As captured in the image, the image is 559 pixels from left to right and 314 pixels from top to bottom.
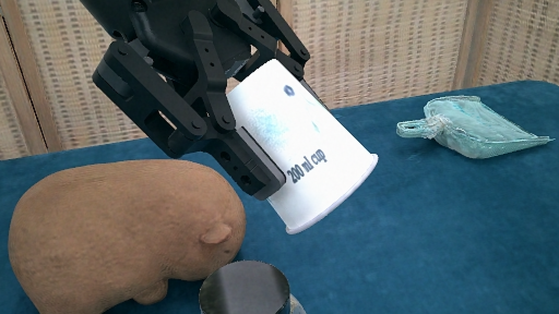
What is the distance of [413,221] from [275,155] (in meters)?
0.339

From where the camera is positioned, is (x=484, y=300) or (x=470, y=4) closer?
(x=484, y=300)

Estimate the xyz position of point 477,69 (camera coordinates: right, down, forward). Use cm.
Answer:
(48.3, -21.4, 118.3)

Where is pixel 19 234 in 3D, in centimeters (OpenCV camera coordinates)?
(-21.5, 6.4, 40.1)

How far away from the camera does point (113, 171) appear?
1.436 feet

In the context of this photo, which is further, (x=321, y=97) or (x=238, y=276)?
(x=321, y=97)

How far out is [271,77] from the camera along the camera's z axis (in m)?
0.260

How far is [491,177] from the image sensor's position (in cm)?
61.5

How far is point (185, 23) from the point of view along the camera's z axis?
10.05 inches

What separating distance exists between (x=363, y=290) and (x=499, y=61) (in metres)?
0.860

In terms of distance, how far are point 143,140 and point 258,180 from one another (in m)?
0.528

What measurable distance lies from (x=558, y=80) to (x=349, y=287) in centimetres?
78.8

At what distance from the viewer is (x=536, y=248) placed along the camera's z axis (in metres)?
0.505

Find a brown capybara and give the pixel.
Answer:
(117, 238)

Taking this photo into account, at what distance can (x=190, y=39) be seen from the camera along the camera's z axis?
25.2 centimetres

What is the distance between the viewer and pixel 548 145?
0.673 m

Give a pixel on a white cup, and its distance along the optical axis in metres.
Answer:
[304, 151], 0.254 metres

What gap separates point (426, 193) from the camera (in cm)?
59.2

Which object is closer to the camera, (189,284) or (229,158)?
(229,158)
